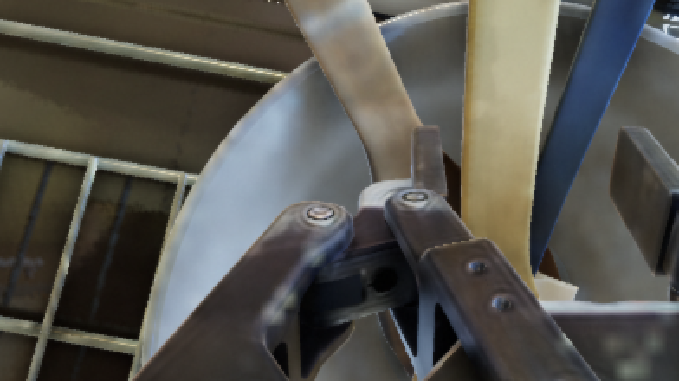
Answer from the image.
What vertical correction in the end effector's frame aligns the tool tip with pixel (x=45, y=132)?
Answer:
Go 54 mm down.
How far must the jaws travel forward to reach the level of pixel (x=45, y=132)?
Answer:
It's 140 mm.
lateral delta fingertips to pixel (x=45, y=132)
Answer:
For pixel (x=45, y=132): 217 mm left.
